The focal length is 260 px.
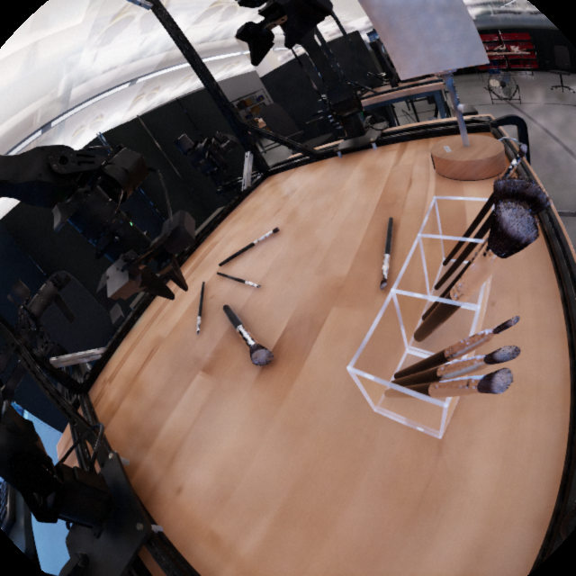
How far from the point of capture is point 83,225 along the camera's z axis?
0.744 ft

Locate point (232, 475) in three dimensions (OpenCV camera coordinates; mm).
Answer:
(-50, 171, 188)

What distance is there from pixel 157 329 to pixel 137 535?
14.42 inches

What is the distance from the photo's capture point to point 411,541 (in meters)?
0.094

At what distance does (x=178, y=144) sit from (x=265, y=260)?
72.1 centimetres

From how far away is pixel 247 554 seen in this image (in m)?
0.125

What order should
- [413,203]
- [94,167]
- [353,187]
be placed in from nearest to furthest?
[94,167], [413,203], [353,187]

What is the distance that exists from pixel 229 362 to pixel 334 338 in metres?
0.132

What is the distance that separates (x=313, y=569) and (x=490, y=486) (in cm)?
13.3

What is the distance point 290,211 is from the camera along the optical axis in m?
0.524

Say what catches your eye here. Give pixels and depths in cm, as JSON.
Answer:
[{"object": "dark brush", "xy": [517, 229], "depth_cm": 7.4}, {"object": "thick black brush", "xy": [256, 355], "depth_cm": 25.7}, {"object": "white lamp", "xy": [419, 40], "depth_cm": 19.1}]

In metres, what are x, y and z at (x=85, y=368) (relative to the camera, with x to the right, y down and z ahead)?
(-0.551, 0.220, 0.529)

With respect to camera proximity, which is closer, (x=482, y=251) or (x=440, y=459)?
(x=482, y=251)

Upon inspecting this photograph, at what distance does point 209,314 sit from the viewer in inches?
15.52

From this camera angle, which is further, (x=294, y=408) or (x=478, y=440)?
(x=294, y=408)

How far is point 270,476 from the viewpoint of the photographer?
175 millimetres

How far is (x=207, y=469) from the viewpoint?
202 mm

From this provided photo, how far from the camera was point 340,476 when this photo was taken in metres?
0.153
